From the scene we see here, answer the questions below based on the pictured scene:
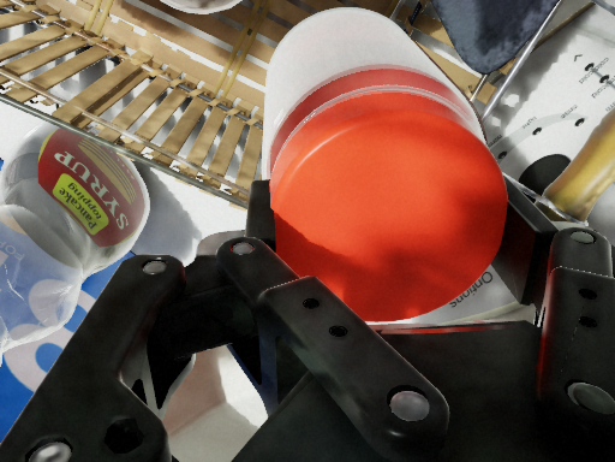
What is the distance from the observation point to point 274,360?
104 mm

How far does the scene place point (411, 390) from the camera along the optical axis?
0.264 ft

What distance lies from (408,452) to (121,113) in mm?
284

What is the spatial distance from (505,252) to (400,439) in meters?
0.09

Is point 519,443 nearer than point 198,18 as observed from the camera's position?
Yes

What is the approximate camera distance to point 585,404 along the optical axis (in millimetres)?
77

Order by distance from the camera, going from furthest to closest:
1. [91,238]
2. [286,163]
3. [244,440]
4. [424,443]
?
[244,440] > [91,238] > [286,163] > [424,443]

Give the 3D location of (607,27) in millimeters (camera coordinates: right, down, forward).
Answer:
(175, -119, 328)

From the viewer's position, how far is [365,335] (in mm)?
90

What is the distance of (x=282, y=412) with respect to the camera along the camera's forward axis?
0.09m

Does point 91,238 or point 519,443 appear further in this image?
point 91,238

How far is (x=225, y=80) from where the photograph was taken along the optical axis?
1.212 ft

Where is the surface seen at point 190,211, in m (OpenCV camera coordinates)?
(-0.087, -0.015, 0.415)

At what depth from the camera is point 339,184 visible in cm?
14.2

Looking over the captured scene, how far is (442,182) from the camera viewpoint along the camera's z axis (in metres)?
0.14

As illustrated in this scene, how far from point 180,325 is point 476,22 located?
0.736ft

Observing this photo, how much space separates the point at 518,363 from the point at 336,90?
8.7 centimetres
